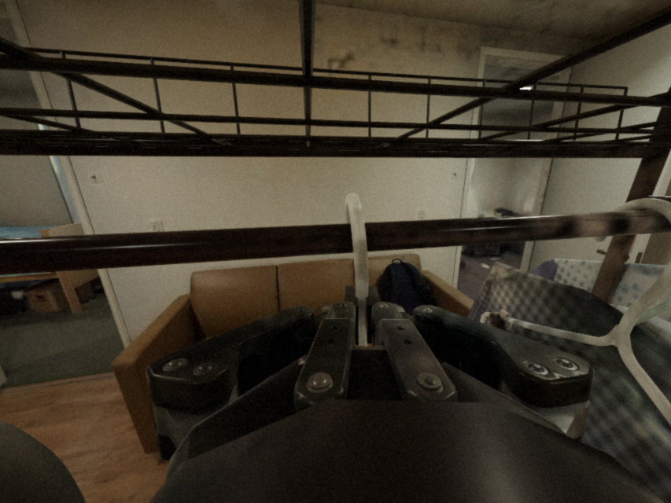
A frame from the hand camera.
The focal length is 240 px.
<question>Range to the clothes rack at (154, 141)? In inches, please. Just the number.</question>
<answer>7.7</answer>
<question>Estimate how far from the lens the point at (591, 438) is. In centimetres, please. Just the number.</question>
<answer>23.5</answer>
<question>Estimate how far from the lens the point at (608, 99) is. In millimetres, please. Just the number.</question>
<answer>64</answer>
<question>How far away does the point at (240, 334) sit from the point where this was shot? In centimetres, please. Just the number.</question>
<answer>8.8</answer>
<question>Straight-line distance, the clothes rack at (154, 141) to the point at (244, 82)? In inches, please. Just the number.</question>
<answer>7.4</answer>
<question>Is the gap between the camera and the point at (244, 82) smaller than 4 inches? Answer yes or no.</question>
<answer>Yes.</answer>
